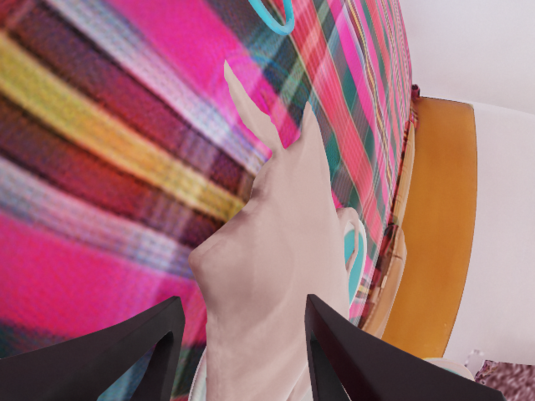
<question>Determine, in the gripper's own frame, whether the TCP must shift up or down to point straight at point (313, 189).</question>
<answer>up</answer>
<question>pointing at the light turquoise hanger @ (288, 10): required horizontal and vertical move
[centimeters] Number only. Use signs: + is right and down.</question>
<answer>2.2, -13.9</answer>
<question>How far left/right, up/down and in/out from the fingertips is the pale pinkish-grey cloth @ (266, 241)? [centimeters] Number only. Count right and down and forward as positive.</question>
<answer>0.9, -2.0, 2.1</answer>
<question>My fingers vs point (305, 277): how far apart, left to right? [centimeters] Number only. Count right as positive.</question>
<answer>3.0</answer>
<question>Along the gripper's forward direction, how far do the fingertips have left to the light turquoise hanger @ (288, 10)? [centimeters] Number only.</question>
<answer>6.8</answer>
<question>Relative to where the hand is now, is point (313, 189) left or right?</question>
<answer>right</answer>
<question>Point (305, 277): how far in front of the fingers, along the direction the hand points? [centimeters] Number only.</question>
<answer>3.3</answer>
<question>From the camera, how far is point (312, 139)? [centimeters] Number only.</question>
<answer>17.3</answer>
